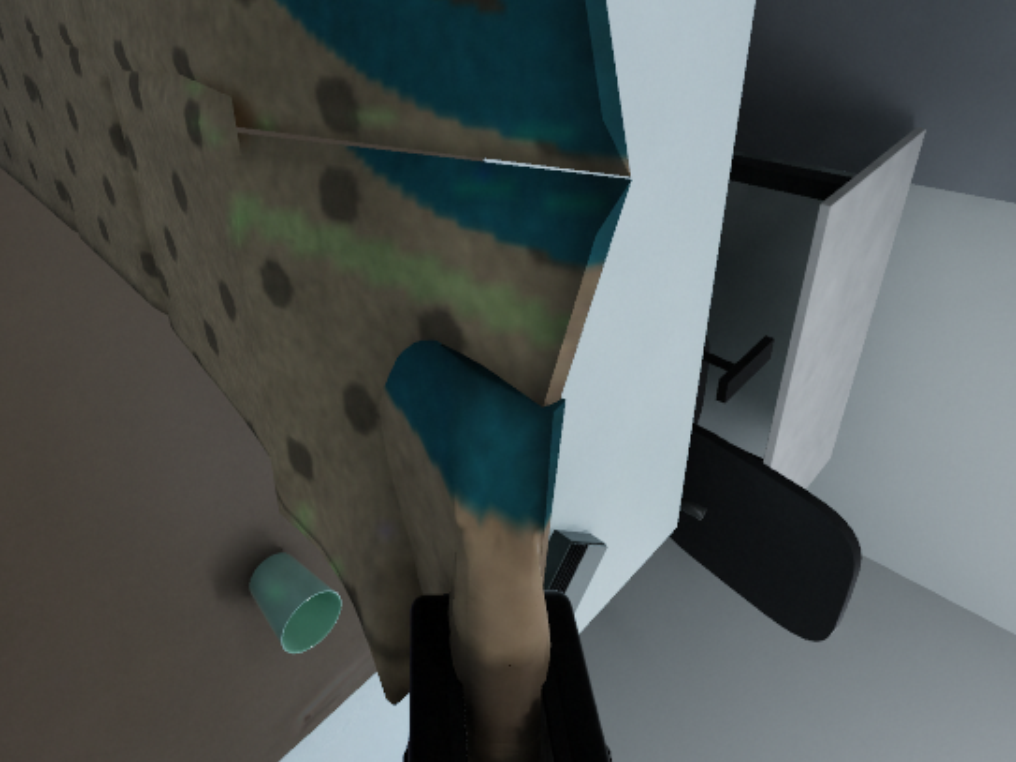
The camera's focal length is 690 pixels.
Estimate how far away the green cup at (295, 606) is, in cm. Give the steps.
Actual size ≈ 10.7 cm
Edge pixels: (256, 567), (325, 636)
Size in the image = √((325 - 256)² + (636 - 567)²) = 98 px
Distance from the camera = focal length · actual size / size in the image = 690 · 10.7 / 98 = 75.3 cm
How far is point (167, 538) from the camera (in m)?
0.676
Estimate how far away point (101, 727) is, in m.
0.701
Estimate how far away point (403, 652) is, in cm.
11.2
